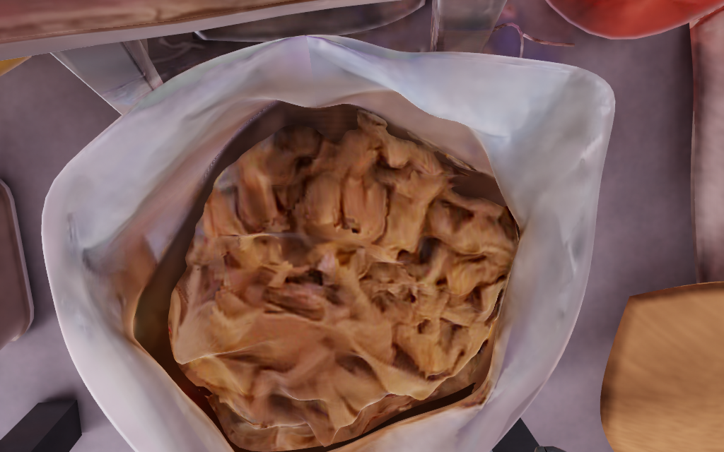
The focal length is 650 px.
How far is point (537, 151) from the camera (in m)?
0.43
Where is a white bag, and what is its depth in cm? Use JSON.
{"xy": [389, 303], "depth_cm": 46.8}
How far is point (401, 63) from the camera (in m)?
0.35
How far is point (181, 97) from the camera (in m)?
0.34
